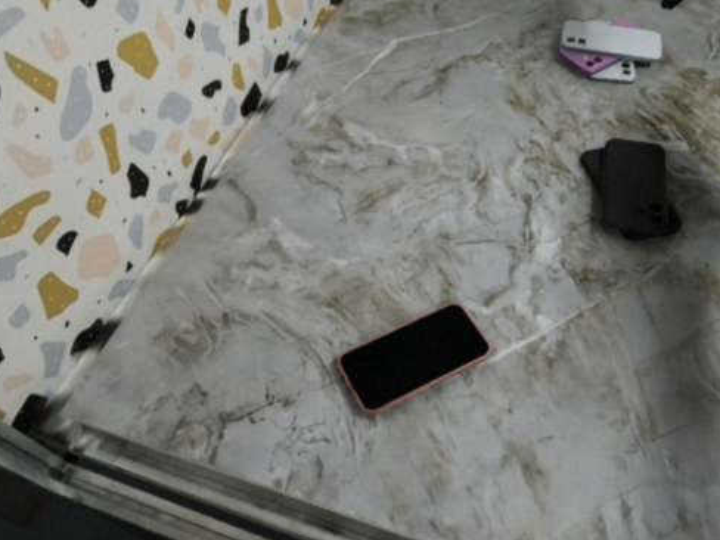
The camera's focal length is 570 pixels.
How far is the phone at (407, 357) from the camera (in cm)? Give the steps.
True size ≈ 14.6 cm
Edges: (351, 386), (474, 324)
Size in the image = sqrt((474 - 351)^2 + (386 - 324)^2) = 138 px
Distance from the camera = focal length * true size / size in the image = 570 * 14.6 / 138 = 60.3 cm
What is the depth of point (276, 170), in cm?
74.9
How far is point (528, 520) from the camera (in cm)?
51.4
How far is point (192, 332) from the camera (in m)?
0.617
